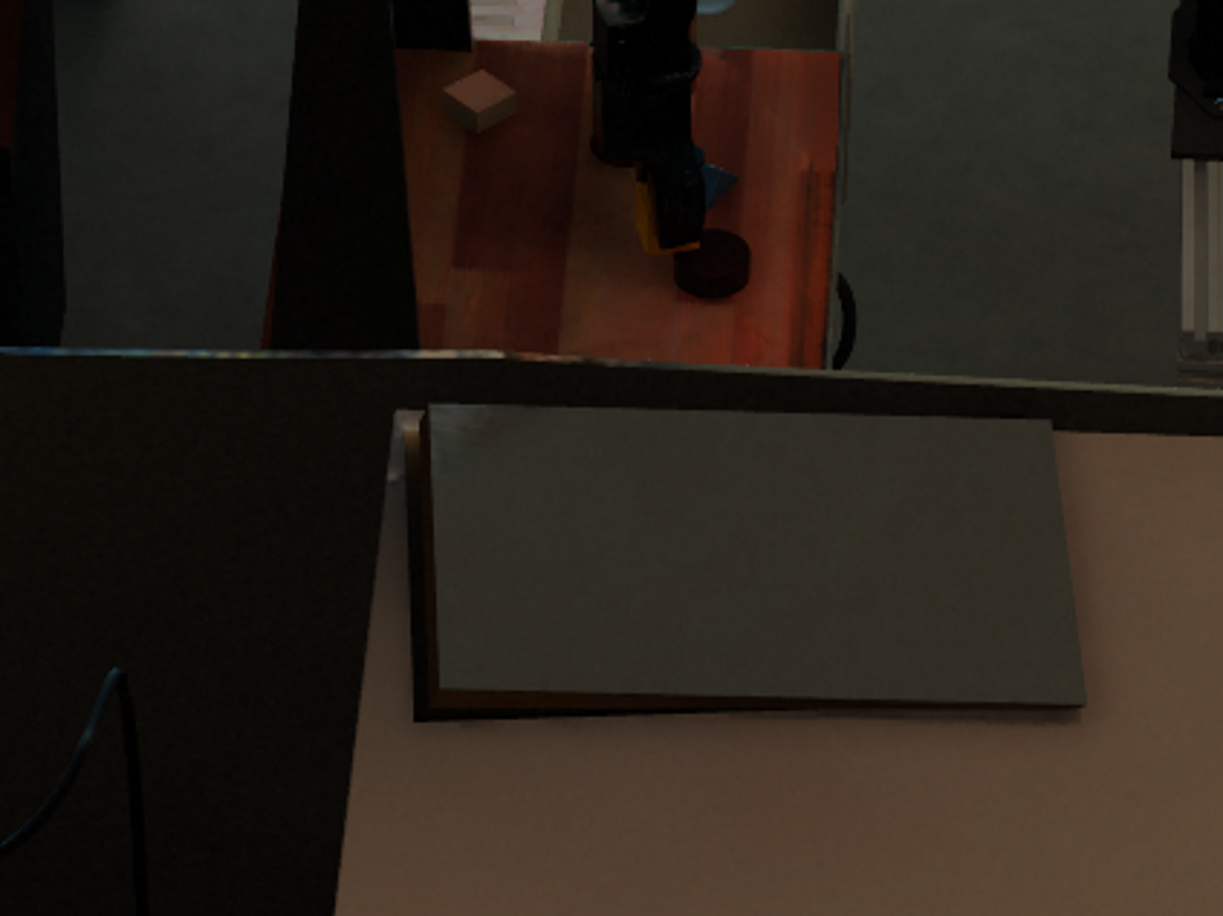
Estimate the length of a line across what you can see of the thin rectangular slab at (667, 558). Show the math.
True span ~ 31.1 cm
Edge pixels: (408, 564), (1066, 551)
Apparent span = sqrt((1066 - 408)**2 + (564 - 551)**2) = 658 px
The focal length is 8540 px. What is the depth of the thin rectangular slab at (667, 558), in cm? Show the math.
Distance from the camera = focal length * true span / apparent span = 8540 * 31.1 / 658 = 403.6 cm
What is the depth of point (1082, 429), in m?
4.18
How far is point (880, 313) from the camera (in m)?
5.35
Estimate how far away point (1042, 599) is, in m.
4.03
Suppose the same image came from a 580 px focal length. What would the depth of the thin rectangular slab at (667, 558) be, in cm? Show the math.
Distance from the camera = focal length * true span / apparent span = 580 * 31.1 / 658 = 27.4 cm
